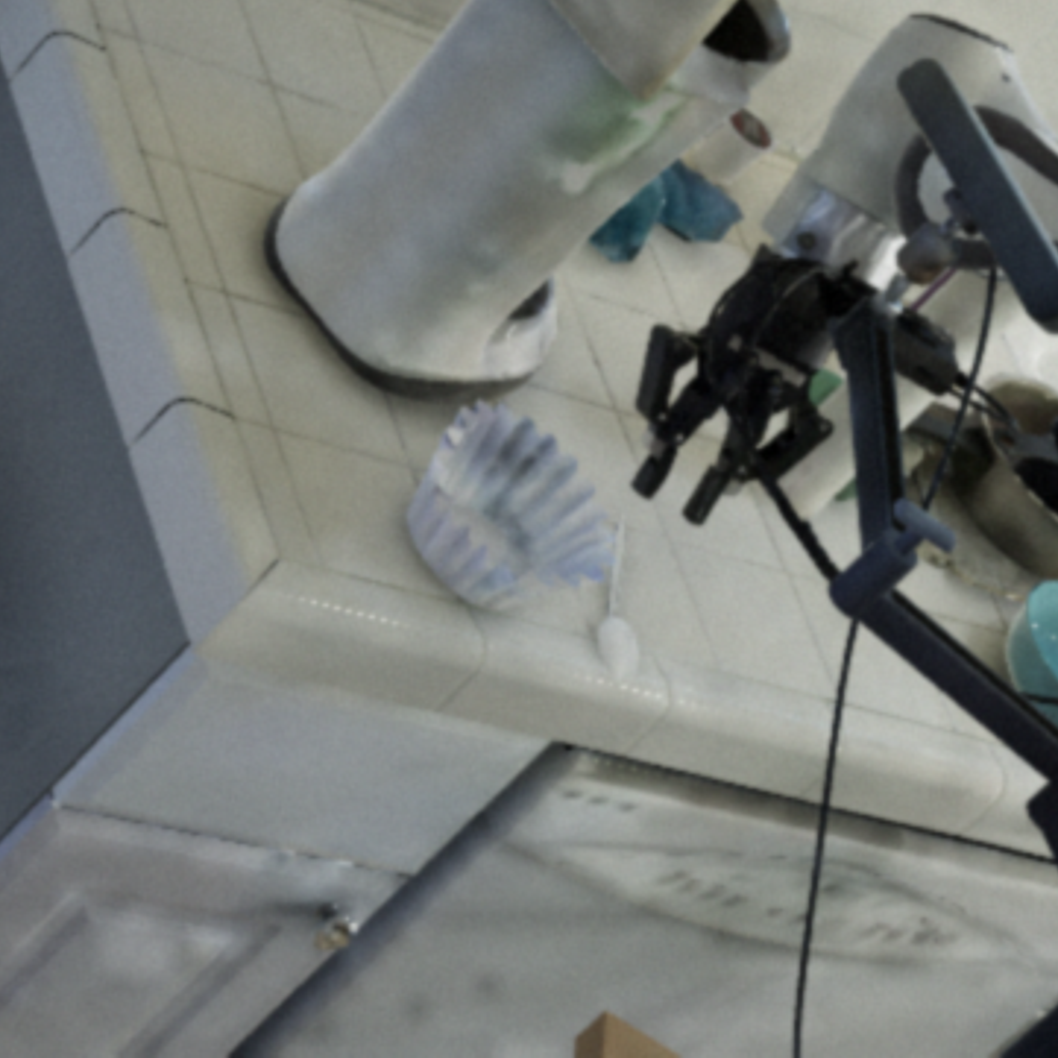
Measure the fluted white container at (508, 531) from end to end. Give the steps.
Actual size: about 13.0 cm
Endpoints: (433, 460), (596, 582)
Size in pixels = sqrt((596 - 433)^2 + (582 - 460)^2) = 204 px
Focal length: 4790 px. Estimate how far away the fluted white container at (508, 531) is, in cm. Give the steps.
Distance from the camera = focal length * actual size / size in pixels = 4790 * 13.0 / 204 = 305.2 cm
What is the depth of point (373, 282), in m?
2.989
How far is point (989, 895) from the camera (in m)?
3.304
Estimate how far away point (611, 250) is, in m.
3.326
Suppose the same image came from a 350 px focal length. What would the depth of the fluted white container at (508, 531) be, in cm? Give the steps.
Distance from the camera = focal length * actual size / size in pixels = 350 * 13.0 / 204 = 22.3 cm
